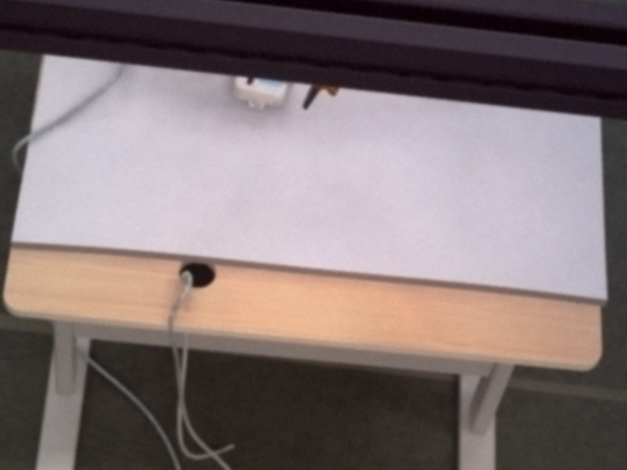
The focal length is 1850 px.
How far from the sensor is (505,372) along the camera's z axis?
2.856 metres

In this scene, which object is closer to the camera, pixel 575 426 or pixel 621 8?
pixel 621 8

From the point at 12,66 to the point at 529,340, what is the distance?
1320mm

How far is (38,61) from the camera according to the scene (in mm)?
3394

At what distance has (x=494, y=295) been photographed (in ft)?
8.193

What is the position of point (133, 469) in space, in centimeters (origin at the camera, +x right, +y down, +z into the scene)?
(-29.0, 37.9, 298.5)

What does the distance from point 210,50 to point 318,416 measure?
7.313 feet

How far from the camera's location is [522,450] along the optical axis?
121.02 inches

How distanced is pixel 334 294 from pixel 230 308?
0.142m

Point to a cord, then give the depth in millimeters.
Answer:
[188, 284], 2420 millimeters

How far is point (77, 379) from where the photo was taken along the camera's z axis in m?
3.025

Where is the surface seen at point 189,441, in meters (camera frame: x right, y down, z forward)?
(-0.203, 0.338, 3.021)

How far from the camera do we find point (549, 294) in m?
2.492

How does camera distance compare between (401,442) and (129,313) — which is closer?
(129,313)

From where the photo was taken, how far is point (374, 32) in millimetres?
853

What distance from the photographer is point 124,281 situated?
2450 millimetres

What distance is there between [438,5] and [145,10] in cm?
13.7

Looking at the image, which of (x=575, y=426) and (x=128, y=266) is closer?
(x=128, y=266)
